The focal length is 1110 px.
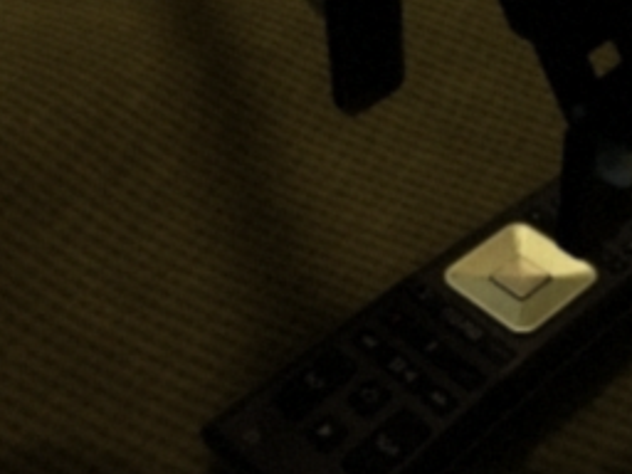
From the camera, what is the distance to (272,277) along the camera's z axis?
0.357 m

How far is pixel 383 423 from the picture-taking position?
285mm

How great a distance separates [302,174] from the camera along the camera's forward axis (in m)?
0.390

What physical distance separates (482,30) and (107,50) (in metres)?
0.146

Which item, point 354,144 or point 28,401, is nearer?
point 28,401

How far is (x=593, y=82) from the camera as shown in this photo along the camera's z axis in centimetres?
22.4

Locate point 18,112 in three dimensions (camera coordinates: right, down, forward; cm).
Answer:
(-10.5, -4.4, 39.6)

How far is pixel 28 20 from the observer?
17.32 inches

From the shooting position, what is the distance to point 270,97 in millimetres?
412

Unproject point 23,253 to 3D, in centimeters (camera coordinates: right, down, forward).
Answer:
(-9.4, 0.5, 36.2)

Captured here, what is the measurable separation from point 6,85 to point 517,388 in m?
0.222

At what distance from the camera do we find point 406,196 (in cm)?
38.0

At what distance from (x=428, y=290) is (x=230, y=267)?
0.247ft

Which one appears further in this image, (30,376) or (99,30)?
(99,30)

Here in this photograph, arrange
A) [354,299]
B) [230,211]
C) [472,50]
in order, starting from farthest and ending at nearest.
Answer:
[472,50] → [230,211] → [354,299]

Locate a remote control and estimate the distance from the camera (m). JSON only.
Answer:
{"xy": [378, 408], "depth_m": 0.289}

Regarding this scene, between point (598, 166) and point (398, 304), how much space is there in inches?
3.44

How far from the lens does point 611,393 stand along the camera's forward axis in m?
0.312
